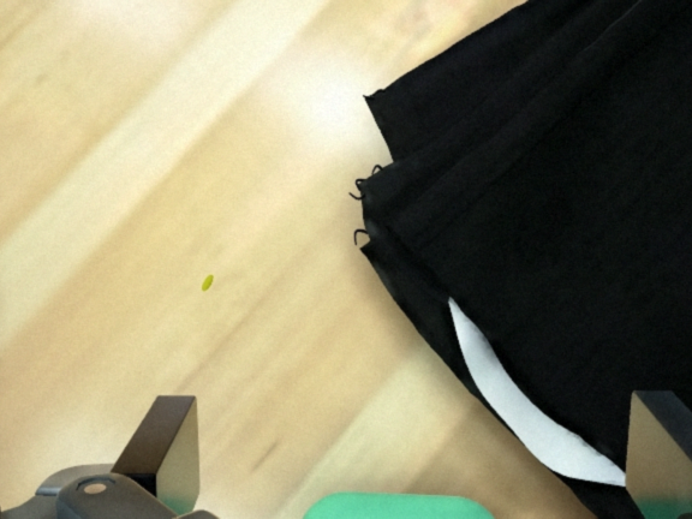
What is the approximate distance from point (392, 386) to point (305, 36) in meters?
0.13

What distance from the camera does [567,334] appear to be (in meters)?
0.26

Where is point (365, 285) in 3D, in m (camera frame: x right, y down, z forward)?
(0.007, 0.009, 0.292)

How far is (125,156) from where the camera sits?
30.6 centimetres

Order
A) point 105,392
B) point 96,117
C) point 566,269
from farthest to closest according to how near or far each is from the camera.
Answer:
point 96,117, point 105,392, point 566,269

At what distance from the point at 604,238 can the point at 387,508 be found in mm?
105

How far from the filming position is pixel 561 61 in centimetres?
27.6

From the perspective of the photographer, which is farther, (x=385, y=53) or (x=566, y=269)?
(x=385, y=53)

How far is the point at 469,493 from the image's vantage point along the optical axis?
0.899ft

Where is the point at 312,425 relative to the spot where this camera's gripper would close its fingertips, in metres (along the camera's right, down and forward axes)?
(-0.025, 0.021, 0.096)

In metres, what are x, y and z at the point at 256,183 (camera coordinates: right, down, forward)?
(-0.031, -0.027, 0.302)

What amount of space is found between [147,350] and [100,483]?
0.16m

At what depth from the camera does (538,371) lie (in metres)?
0.26

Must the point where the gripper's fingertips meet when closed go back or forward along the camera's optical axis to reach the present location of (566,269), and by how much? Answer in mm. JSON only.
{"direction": "forward", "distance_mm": 77}

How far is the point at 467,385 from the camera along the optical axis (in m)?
0.26

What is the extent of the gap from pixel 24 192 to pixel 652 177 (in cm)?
21.2

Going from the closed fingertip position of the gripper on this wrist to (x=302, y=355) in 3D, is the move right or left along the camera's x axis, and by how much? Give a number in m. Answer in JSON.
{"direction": "left", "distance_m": 0.029}

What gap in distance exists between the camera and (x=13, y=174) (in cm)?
30.5

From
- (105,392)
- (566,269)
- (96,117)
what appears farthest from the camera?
(96,117)

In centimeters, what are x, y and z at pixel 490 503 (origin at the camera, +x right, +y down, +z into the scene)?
(4.6, 7.8, 27.3)

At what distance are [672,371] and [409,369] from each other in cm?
8.2

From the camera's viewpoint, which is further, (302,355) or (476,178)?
(302,355)

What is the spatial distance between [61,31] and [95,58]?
1.7cm

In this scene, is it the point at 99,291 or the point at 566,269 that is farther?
the point at 99,291

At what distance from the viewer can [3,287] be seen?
295mm

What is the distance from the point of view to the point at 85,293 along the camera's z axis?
0.964 ft

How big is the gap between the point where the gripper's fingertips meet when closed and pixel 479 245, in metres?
0.09
